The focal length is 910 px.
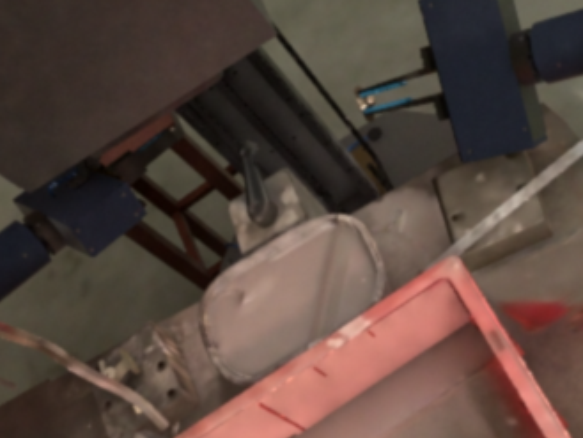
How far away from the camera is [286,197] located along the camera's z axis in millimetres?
1020

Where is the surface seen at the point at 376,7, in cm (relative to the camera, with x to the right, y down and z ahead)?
(22.0, -54.4, 235.1)

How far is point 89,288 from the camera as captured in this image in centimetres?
237.3

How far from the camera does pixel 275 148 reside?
1.346 metres

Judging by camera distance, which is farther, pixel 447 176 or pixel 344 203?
pixel 344 203

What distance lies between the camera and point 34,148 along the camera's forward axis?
0.876 m

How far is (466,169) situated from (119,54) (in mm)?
352

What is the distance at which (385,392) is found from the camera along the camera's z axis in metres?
0.844

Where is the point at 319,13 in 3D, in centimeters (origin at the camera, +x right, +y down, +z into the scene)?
(7.7, -54.7, 244.0)

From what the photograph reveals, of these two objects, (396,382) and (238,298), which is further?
(238,298)

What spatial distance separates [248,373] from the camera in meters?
0.913

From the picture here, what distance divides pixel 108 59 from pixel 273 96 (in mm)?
507

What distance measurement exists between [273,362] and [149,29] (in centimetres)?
33.8

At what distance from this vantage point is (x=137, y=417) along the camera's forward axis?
97.1 centimetres

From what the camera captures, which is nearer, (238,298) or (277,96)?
(238,298)

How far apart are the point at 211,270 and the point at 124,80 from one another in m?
1.082

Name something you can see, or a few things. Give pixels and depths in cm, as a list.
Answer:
- grey block (486, 185): 89.2 cm
- grey strip (550, 174): 86.1 cm
- grey lever (256, 211): 99.6 cm

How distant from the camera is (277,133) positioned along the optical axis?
1370 mm
